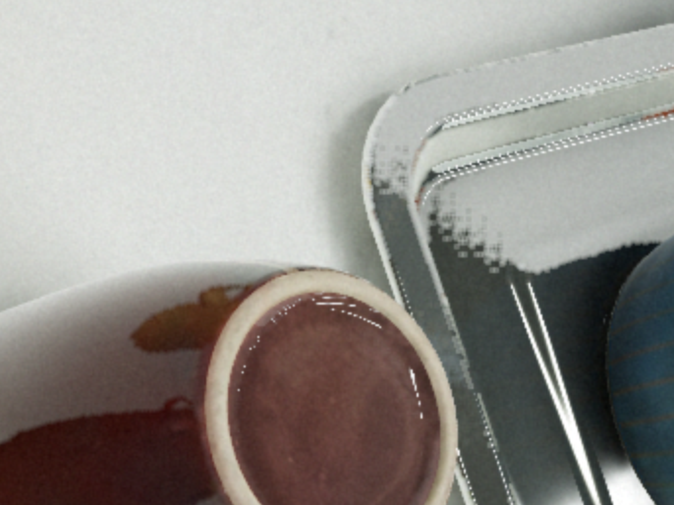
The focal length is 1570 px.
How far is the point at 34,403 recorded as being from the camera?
0.228 metres

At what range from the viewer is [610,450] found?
35.7cm

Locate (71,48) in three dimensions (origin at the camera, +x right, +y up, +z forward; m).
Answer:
(-0.052, 0.040, 0.306)

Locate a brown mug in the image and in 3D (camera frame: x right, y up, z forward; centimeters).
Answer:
[77,445], at (-3.6, -2.7, 21.8)

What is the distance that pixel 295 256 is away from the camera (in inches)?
12.78

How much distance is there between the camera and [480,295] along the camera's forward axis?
349mm

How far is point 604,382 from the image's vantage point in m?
0.361

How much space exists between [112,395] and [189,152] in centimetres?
10.9

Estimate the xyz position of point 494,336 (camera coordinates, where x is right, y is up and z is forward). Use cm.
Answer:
(3.4, -1.8, 34.8)

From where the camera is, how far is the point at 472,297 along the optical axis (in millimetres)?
347

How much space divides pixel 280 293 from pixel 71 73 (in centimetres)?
11.1

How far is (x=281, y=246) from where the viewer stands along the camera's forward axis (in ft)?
1.061

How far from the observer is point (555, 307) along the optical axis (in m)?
0.358
